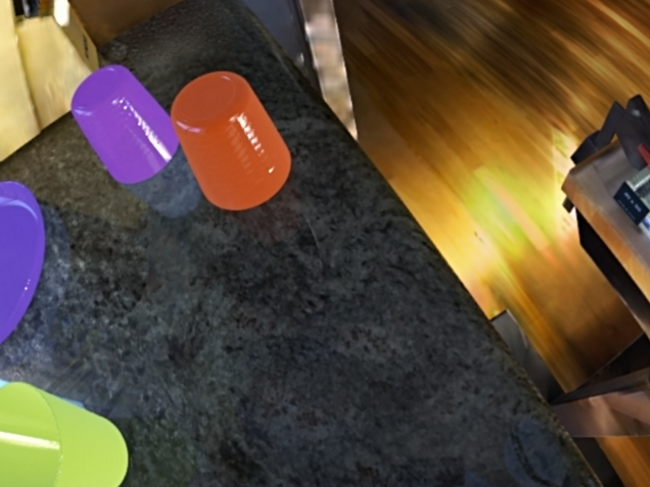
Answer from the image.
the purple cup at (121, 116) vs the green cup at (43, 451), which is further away The purple cup.
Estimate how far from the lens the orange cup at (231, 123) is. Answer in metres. 0.271 metres.
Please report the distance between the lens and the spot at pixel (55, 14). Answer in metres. 0.345 metres.
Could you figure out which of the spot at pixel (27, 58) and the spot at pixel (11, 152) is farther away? The spot at pixel (11, 152).
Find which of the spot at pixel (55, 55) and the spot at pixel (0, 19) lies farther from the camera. The spot at pixel (55, 55).
